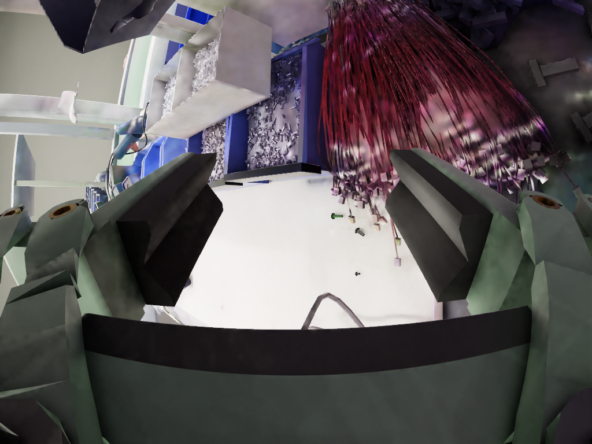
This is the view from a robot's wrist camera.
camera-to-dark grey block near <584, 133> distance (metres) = 0.13
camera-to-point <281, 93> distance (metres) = 0.29
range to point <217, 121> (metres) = 0.34
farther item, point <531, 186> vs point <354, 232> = point <354, 232>
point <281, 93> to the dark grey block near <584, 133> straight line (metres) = 0.28
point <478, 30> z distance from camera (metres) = 0.17
